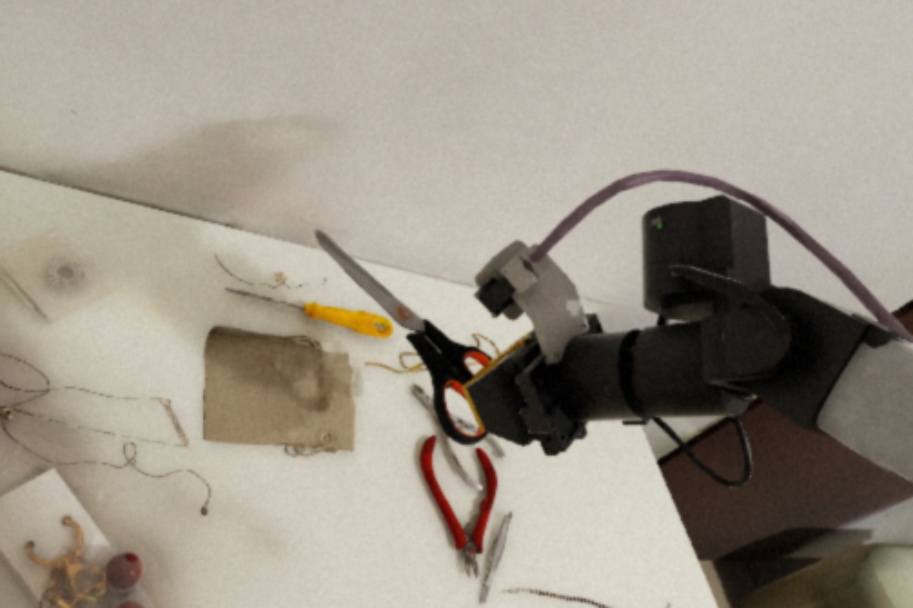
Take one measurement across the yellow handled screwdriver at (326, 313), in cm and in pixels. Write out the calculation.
True size ≈ 15.8 cm
Opposite edges: (225, 287), (393, 330)
Size in pixels = sqrt((393 - 225)^2 + (330 - 287)^2) = 173 px
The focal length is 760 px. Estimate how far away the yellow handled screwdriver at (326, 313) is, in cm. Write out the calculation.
Distance from the camera = focal length * true size / size in pixels = 760 * 15.8 / 173 = 69.4 cm
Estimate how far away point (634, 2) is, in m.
0.594
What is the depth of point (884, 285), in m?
1.028
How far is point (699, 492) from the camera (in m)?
1.520
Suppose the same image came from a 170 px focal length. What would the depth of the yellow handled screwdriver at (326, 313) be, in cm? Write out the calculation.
Distance from the camera = focal length * true size / size in pixels = 170 * 15.8 / 173 = 15.5 cm
